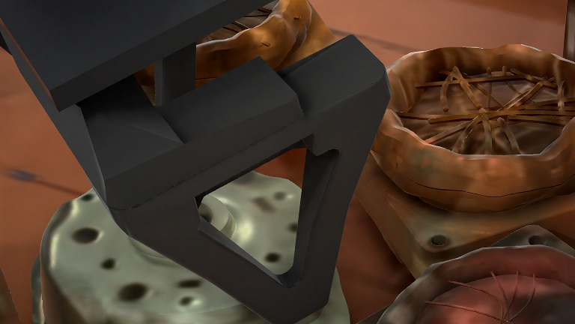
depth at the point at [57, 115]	36.5 centimetres
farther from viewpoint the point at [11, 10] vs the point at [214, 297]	the point at [214, 297]
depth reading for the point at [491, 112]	45.5 centimetres
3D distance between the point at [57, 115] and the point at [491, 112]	14.2 centimetres
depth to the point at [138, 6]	34.5 centimetres
